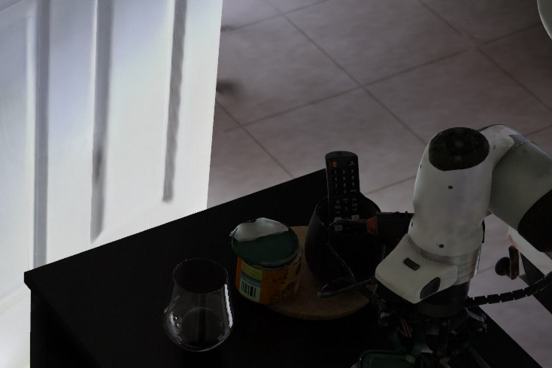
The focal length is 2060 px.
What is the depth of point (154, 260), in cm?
276.0
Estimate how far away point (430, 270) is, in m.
2.389
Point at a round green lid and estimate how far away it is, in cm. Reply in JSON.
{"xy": [272, 244], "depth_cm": 268.7}
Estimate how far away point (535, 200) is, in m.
2.351
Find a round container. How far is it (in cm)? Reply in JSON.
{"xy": [283, 279], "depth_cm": 266.9}
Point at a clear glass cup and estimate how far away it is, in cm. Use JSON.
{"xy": [189, 322], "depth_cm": 257.1}
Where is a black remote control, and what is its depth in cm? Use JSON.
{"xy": [347, 178], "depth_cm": 268.1}
